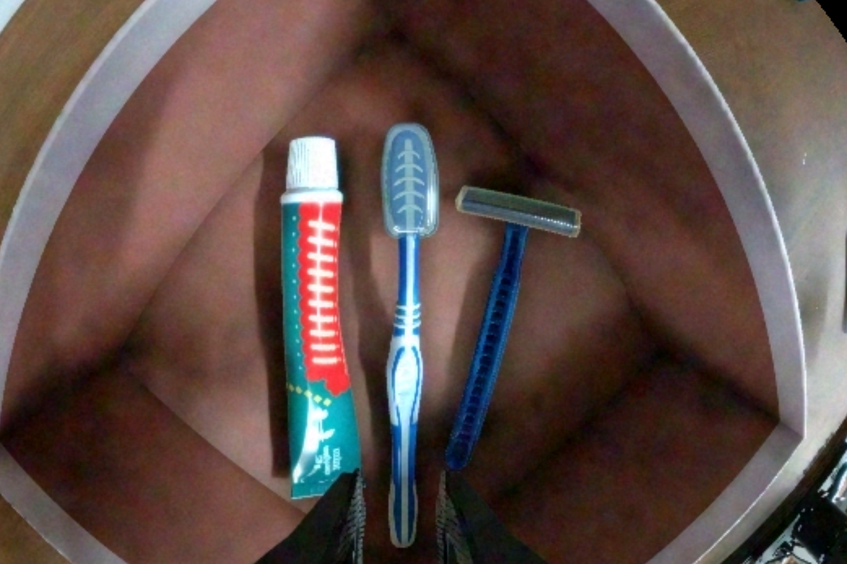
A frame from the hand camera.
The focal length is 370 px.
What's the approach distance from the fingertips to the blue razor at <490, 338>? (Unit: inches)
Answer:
2.3
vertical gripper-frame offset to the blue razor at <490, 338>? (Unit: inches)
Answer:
up by 0.6
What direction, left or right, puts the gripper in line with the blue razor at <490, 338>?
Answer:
right
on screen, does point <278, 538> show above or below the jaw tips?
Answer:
below
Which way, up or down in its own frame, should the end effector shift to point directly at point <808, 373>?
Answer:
down
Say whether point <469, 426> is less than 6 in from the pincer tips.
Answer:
yes
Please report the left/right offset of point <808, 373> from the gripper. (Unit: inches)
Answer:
right by 14.0
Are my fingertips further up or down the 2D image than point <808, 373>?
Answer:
down
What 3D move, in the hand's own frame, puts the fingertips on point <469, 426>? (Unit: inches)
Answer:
right by 1.1, down by 0.9, forward by 2.1
